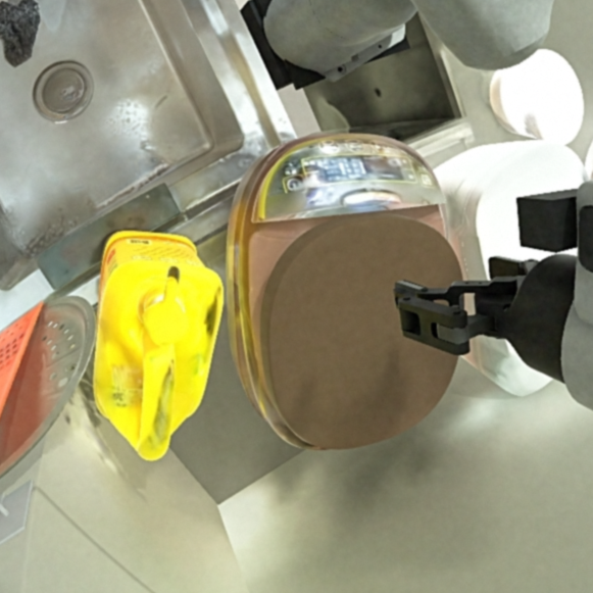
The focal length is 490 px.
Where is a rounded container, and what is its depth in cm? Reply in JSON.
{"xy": [384, 199], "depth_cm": 49.0}
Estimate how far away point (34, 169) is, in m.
0.695
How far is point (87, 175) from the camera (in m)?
0.742
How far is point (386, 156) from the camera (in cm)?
51.0
